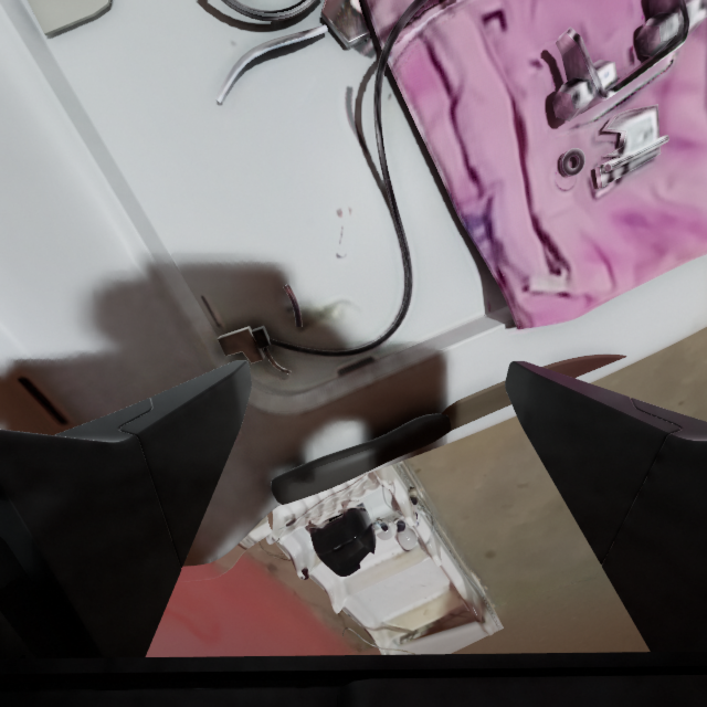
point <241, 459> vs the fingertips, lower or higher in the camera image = lower
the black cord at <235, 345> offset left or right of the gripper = 6.9cm left
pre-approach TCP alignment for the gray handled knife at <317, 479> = 2.8cm left, 8.3cm down
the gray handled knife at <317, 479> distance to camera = 17.9cm
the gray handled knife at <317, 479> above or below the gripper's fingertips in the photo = below
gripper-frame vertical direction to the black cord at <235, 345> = down
